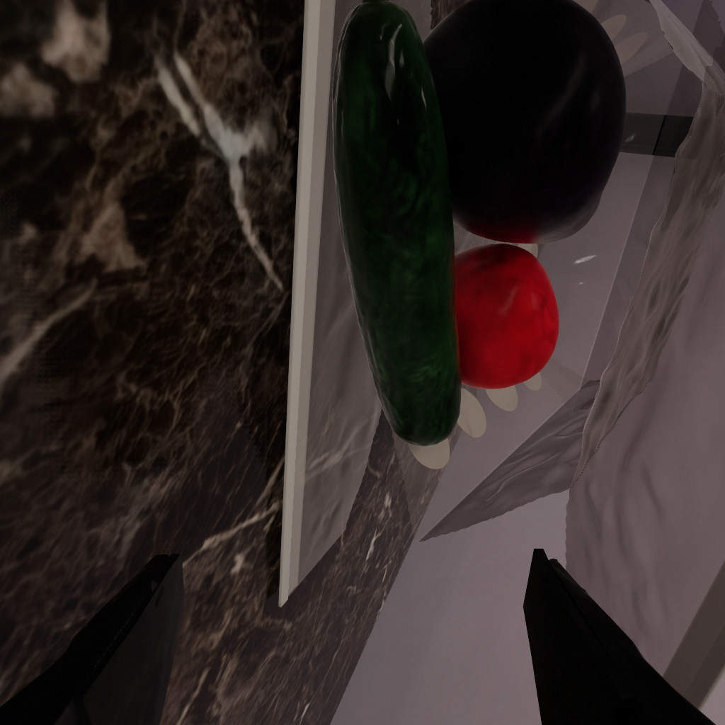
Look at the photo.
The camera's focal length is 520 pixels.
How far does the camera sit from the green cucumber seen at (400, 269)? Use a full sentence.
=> From where the picture was taken, the green cucumber seen at (400, 269) is about 15.9 centimeters away.
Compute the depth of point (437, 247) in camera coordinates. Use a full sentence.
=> From the look of it, point (437, 247) is 15.8 centimeters from the camera.
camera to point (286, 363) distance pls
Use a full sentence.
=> The camera is separated from point (286, 363) by 17.7 centimeters.
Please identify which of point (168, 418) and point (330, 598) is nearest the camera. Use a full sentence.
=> Of point (330, 598) and point (168, 418), the one nearer the lens is point (168, 418).
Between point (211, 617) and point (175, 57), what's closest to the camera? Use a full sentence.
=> Depth-wise, of point (211, 617) and point (175, 57), the nearer is point (175, 57).
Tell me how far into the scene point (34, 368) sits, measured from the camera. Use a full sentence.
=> Measured from the camera, point (34, 368) is 10.1 centimeters away.
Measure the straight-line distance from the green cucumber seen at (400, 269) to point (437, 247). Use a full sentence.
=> The Euclidean distance from the green cucumber seen at (400, 269) to point (437, 247) measures 1.3 centimeters.
